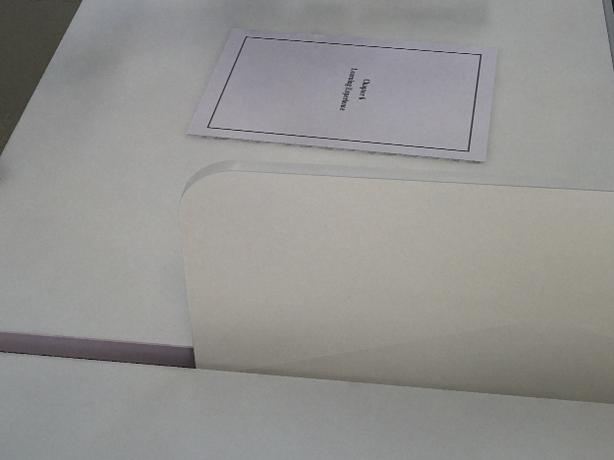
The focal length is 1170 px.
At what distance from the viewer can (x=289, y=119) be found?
3.916 feet

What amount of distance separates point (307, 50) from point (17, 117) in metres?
1.380

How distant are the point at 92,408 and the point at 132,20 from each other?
600mm

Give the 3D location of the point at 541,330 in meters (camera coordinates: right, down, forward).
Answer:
(0.173, 0.074, 0.874)

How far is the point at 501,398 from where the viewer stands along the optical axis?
35.66 inches

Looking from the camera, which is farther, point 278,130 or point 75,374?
point 278,130

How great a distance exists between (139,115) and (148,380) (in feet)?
1.233

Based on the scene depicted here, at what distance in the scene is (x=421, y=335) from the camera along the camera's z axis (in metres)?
0.893

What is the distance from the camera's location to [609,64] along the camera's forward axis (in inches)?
49.93

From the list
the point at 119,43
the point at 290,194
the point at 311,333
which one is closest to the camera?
the point at 290,194

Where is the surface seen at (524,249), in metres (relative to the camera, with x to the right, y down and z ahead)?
(0.151, 0.013, 0.823)

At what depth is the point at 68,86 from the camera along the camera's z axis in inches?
49.28

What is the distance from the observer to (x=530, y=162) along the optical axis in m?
1.136

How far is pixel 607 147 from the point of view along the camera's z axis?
1153mm

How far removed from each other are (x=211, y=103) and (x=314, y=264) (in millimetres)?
407

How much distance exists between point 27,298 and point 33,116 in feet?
0.921

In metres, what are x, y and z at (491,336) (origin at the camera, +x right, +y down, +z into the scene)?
(0.138, 0.080, 0.884)

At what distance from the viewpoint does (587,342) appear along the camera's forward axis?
0.876 meters

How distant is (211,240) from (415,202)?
154 millimetres

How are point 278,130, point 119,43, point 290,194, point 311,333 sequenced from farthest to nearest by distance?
point 119,43 > point 278,130 > point 311,333 > point 290,194

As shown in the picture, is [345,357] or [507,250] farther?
[345,357]

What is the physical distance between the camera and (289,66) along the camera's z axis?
1.271 m

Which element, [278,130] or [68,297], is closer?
[68,297]
